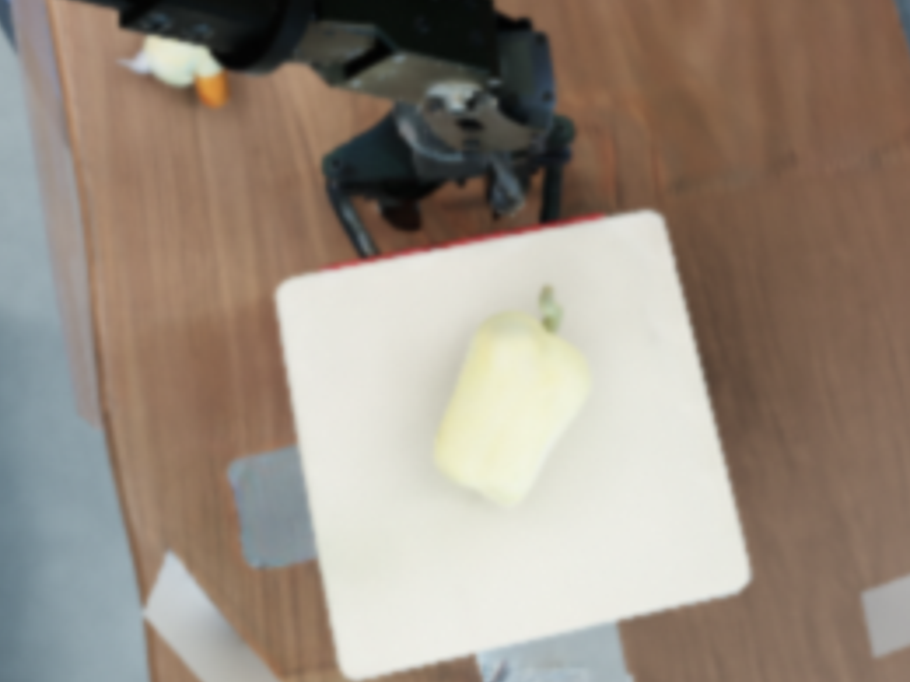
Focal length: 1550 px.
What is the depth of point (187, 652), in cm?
64.0
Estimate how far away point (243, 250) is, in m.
0.69
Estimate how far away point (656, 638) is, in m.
0.66
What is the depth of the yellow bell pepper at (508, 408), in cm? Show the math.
Real size ≈ 7.1 cm
Opposite edges: (470, 485), (559, 308)
Size in pixels = √((559 - 470)² + (485 - 308)²) = 198 px
Distance from the camera = focal length · real size / size in pixels = 1550 · 7.1 / 198 = 55.6 cm
